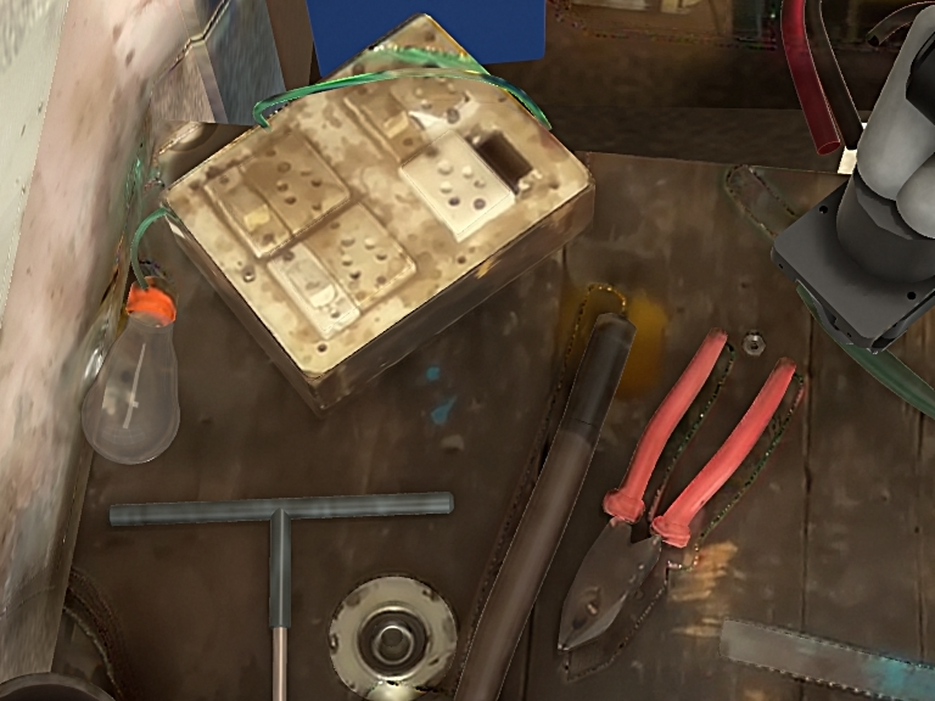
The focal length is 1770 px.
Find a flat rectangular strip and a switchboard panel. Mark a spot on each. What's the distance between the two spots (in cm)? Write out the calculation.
Flat rectangular strip: at (845, 663), depth ~ 86.7 cm
Switchboard panel: at (380, 236), depth ~ 90.4 cm
Difference across the image ~ 31.3 cm
Depth difference = 90.4 - 86.7 = 3.7 cm
Straight-line distance = sqrt(difference across the image**2 + depth difference**2) = sqrt(31.3**2 + 3.7**2) = 31.5 cm
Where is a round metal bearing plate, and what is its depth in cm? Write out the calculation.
Position in the image: (388, 617)
Edge pixels: (328, 638), (456, 638)
Size in the image = 456 - 328 = 128 px
True size ~ 6.3 cm
Distance = focal length * true size / size in the image = 1770 * 6.3 / 128 = 87.1 cm
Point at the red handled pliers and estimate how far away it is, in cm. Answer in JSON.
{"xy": [611, 558], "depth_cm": 88.1}
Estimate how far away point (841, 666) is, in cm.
86.7
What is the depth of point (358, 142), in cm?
92.6
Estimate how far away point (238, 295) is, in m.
0.898
